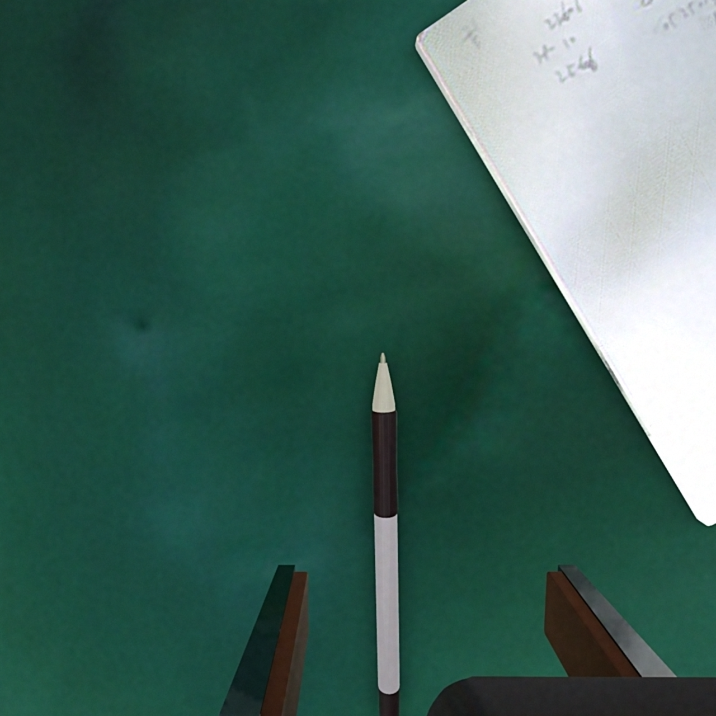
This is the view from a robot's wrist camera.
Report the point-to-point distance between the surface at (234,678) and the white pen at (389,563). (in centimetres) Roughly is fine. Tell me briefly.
The distance is about 10 centimeters.
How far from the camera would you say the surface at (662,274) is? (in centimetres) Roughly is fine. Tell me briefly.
17 centimeters, roughly.
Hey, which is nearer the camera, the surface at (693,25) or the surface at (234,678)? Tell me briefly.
Should be the surface at (234,678).
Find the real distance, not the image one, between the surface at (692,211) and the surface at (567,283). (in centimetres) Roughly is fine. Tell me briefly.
About 5 centimeters.
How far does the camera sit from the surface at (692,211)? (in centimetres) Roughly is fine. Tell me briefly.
16 centimeters from the camera.
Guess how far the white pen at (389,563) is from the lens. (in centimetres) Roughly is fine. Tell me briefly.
The white pen at (389,563) sits about 17 centimeters away.
